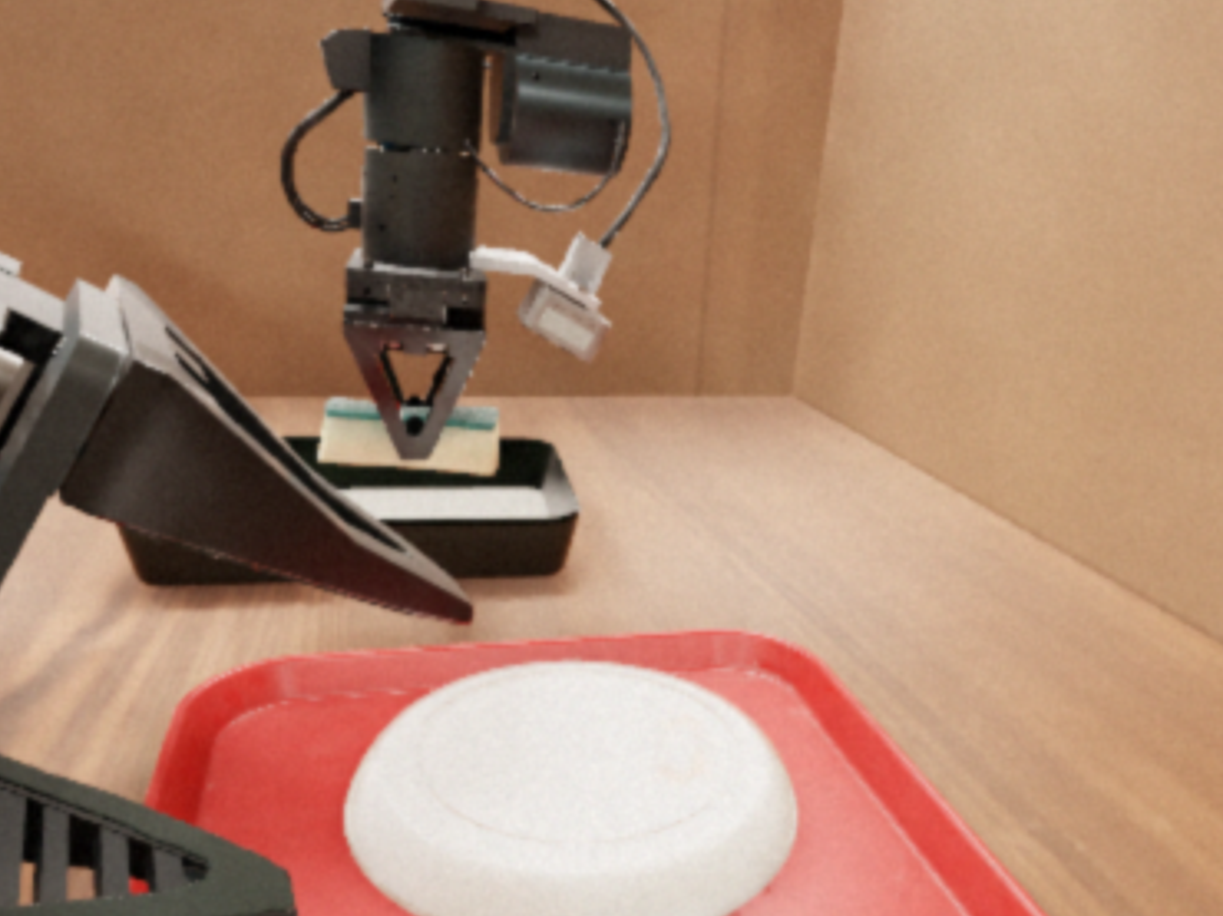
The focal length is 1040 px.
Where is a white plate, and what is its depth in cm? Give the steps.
Location: (669, 811)
Endpoints: (347, 838), (782, 766)
Size in pixels = √((782 - 347)² + (838 - 766)²) = 441 px
Real size ≈ 16.9 cm
Depth = focal length × real size / size in pixels = 1040 × 16.9 / 441 = 39.9 cm
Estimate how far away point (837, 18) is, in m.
1.08
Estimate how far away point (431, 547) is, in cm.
62.3
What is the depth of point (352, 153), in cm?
98.5
